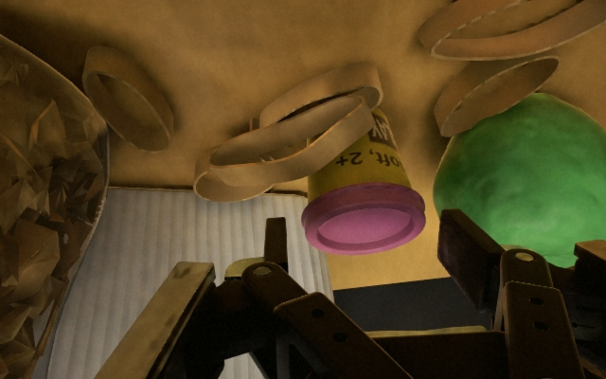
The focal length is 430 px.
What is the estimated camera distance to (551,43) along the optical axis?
0.154 metres

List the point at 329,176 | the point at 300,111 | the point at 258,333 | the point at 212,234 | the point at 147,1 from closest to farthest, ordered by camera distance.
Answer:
the point at 258,333, the point at 147,1, the point at 329,176, the point at 300,111, the point at 212,234

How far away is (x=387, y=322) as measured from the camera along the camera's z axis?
1.536 ft

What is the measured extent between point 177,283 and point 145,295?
0.355 feet

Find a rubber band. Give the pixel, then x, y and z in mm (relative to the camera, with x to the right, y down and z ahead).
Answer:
[557,29], at (92, -58, 155)

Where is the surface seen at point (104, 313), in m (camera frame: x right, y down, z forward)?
(-0.090, 0.056, 0.195)

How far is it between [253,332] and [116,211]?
138 millimetres

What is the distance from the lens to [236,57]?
166 mm

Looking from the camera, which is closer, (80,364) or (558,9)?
(558,9)

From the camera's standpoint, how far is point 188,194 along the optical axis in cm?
23.8

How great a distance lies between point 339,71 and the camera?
17.3 cm

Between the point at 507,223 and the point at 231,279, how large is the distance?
11.4 centimetres

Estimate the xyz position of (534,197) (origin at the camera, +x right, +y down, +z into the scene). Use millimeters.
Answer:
(91, 3, 169)

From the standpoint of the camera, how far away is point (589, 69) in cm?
18.6

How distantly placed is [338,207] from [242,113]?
66 mm

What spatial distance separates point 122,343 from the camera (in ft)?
0.286

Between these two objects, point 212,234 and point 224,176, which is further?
point 212,234

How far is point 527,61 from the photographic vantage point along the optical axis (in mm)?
161
